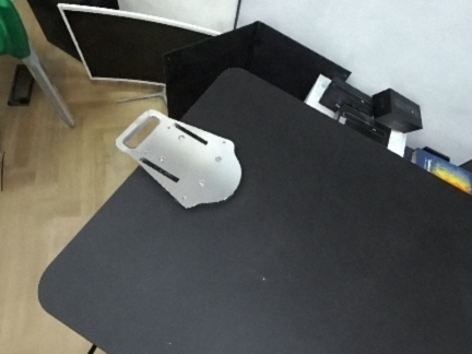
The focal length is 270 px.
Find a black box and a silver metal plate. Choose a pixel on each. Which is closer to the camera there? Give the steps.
Black box: at (339, 95), depth ≈ 104.2 cm
Silver metal plate: at (199, 170), depth ≈ 60.8 cm
Compare the depths: 60.8 < 104.2
Closer to the camera: silver metal plate
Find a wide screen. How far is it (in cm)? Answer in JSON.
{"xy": [111, 35], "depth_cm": 125.5}
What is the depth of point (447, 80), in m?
0.981
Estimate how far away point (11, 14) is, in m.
0.814
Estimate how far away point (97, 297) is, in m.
0.472
